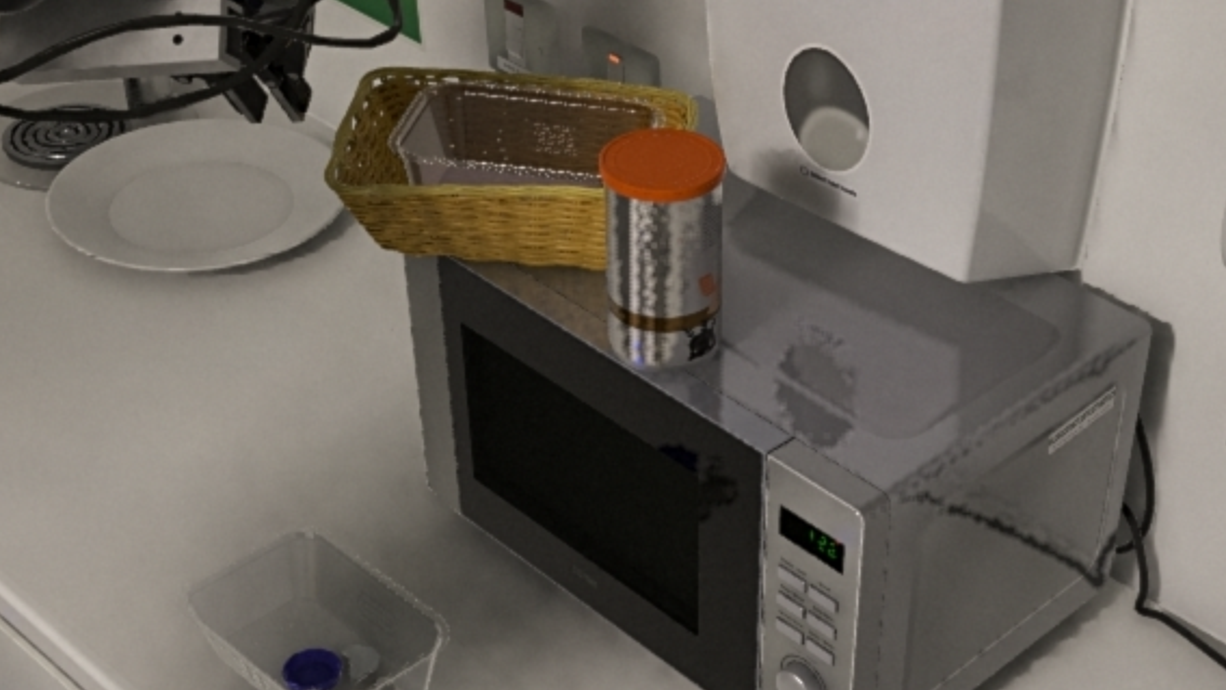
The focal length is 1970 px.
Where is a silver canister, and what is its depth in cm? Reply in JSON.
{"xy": [643, 301], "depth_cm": 119.6}
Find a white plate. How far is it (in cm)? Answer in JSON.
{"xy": [182, 206], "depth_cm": 182.3}
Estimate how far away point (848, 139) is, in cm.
126.8
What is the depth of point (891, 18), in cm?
119.6
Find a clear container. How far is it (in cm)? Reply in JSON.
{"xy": [288, 617], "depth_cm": 140.9}
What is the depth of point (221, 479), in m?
1.529
